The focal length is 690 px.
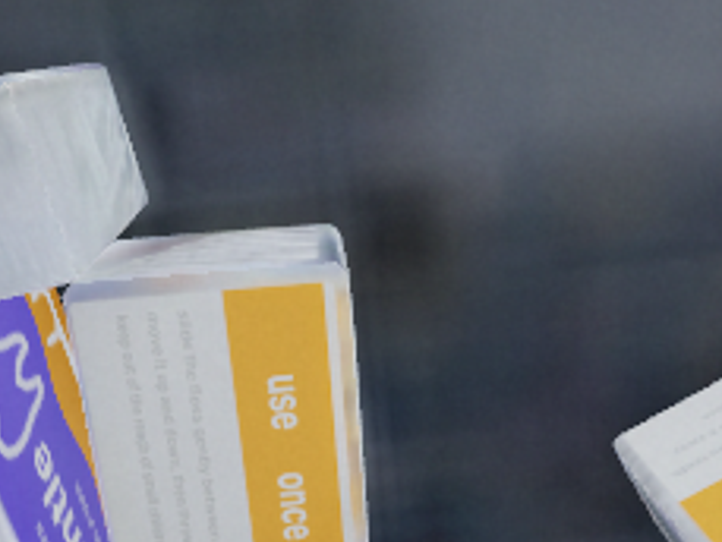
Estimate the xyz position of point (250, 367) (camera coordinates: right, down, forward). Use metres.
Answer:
(-0.023, 0.019, 0.141)

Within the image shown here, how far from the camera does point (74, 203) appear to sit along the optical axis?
0.366 feet

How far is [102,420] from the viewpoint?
14.2 cm

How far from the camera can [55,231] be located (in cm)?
10.7

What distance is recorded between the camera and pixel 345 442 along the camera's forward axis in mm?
148

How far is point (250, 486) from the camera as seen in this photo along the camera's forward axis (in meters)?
0.15

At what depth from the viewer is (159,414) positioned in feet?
0.47

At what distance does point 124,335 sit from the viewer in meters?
0.14

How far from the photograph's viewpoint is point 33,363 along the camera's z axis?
0.477 ft

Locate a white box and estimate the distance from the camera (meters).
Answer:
(184,386), 0.141 meters
